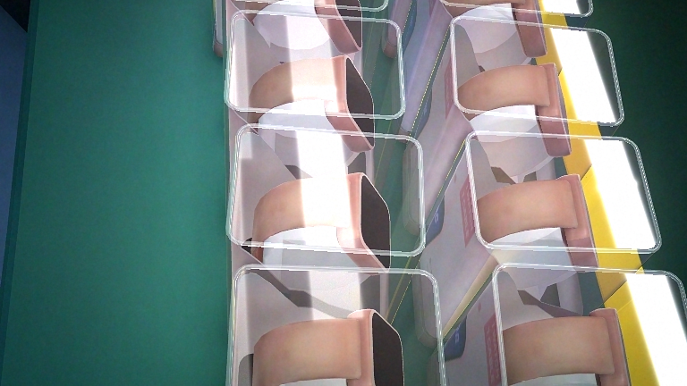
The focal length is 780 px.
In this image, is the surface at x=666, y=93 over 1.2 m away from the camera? No
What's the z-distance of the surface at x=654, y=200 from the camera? Somewhere near 0.541 m.
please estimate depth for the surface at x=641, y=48 About 0.611 m from the camera.
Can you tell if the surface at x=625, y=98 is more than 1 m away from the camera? No
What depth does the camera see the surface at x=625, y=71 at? 0.597 m from the camera.
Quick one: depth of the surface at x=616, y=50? Estimated at 0.607 m.
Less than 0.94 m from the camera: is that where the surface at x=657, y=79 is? Yes
